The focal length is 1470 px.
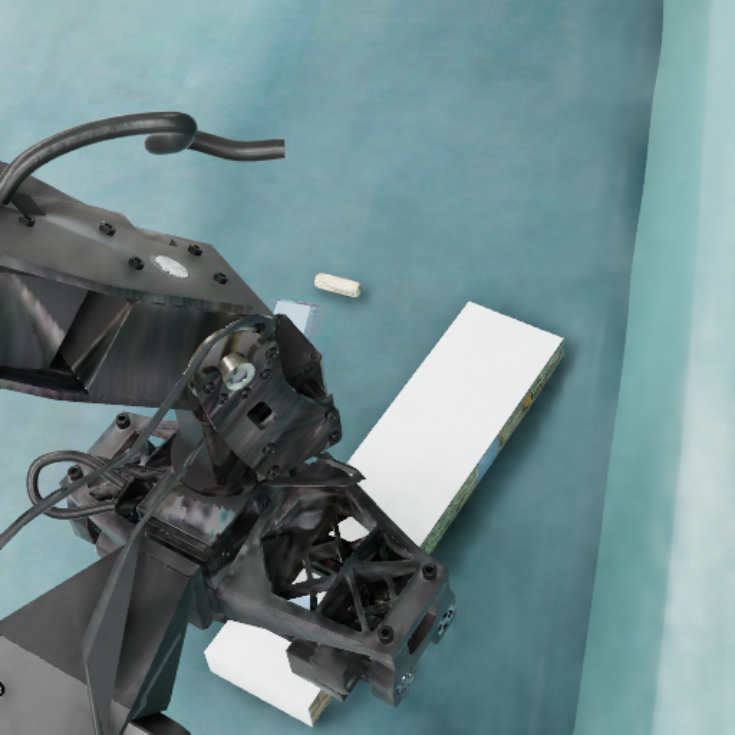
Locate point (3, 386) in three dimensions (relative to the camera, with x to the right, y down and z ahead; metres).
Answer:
(-0.100, 0.005, 0.405)

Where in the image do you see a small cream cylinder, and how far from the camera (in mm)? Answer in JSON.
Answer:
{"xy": [342, 286], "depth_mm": 756}

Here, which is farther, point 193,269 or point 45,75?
point 45,75

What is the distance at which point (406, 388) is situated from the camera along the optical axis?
696 millimetres

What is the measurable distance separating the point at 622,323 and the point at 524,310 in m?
0.050

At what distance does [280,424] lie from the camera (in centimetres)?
47.3

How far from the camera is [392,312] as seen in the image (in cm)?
75.1

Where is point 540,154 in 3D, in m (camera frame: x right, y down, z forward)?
(0.096, -0.118, 0.816)

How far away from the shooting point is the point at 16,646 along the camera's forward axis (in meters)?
0.460

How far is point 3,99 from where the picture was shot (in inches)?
35.06

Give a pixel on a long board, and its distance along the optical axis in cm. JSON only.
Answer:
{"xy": [432, 408], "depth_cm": 68.7}

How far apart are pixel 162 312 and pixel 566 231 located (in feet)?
1.300

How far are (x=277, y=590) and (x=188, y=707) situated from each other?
0.124 m

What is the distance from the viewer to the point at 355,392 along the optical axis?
71.9cm

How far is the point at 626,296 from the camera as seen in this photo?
0.741 metres

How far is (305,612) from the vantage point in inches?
19.96

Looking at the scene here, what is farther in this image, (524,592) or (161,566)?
(524,592)

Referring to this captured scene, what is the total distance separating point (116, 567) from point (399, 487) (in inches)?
8.25
